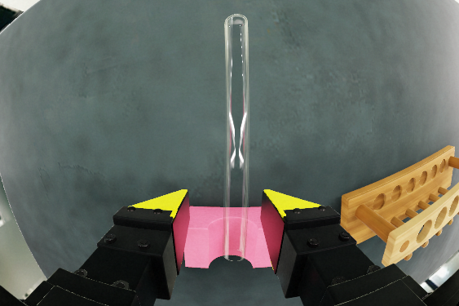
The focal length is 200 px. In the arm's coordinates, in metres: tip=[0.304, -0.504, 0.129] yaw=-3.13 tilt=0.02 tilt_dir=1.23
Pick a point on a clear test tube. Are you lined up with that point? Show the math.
Clear test tube: pixel (239, 127)
Spot straight below the gripper: (224, 183)
Gap right in the picture: about 0.009 m
Gap up in the picture: about 0.042 m
Picture right, in the arm's axes = (cos(yaw), sin(yaw)) = (cos(-3.13), sin(-3.13)) = (-1.000, -0.012)
Picture up, in the arm's axes = (-sin(yaw), cos(yaw)) = (0.012, -1.000)
Move = gap right * picture right + gap up * picture up = 0.009 * (-1.000, -0.012) + 0.042 * (0.012, -1.000) = (-0.008, -0.042) m
Goal = tip + move = (0.304, -0.504) + (-0.008, -0.042) = (0.296, -0.546) m
Length of the move = sqrt((-0.008)^2 + (-0.042)^2) = 0.043 m
Lined up (within 0.02 m)? 0.043 >= 0.02, so no
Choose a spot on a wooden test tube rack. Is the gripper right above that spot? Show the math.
Wooden test tube rack: pixel (386, 200)
Spot straight below the gripper: (224, 183)
Gap right in the picture: about 0.184 m
Gap up in the picture: about -0.034 m
Picture right, in the arm's axes = (cos(yaw), sin(yaw)) = (cos(-3.13), sin(-3.13)) = (-1.000, -0.012)
Picture up, in the arm's axes = (-sin(yaw), cos(yaw)) = (0.012, -1.000)
Move = gap right * picture right + gap up * picture up = 0.184 * (-1.000, -0.012) + (-0.034) * (0.012, -1.000) = (-0.184, 0.032) m
Goal = tip + move = (0.304, -0.504) + (-0.184, 0.032) = (0.120, -0.472) m
Length of the move = sqrt((-0.184)^2 + 0.032^2) = 0.187 m
Lined up (within 0.02 m)? 0.187 >= 0.02, so no
